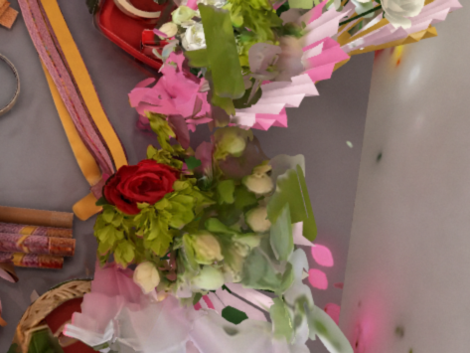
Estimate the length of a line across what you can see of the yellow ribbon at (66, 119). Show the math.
Real size ≈ 13.8 cm
Endpoints: (45, 77), (98, 182)
Size in the image = √((98 - 45)² + (182 - 77)²) = 118 px
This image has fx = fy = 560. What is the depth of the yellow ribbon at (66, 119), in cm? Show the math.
Distance = focal length · real size / size in the image = 560 · 13.8 / 118 = 65.5 cm
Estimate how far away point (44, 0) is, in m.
0.668
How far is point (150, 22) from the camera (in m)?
0.655
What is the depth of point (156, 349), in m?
0.433
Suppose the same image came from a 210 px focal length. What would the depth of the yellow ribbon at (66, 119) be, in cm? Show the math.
Distance = focal length · real size / size in the image = 210 · 13.8 / 118 = 24.6 cm
